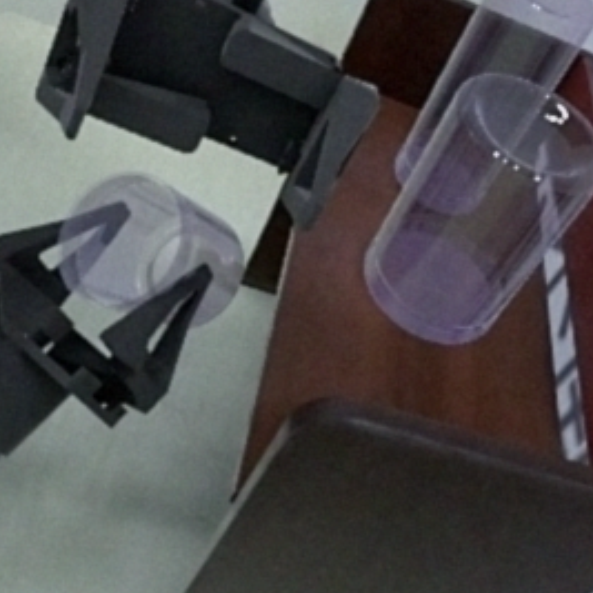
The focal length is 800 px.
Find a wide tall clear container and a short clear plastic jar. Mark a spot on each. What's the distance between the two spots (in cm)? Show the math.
Wide tall clear container: at (458, 232), depth ≈ 44.5 cm
Short clear plastic jar: at (129, 265), depth ≈ 44.9 cm
Gap in the image plane ≈ 18.5 cm
Depth gap = 44.9 − 44.5 = 0.4 cm
Distance = √(gap in the image plane² + depth gap²) = √(18.5² + 0.4²) = 18.5 cm
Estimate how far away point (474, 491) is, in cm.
34.9
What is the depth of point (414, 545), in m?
0.386
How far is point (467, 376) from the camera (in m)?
0.496
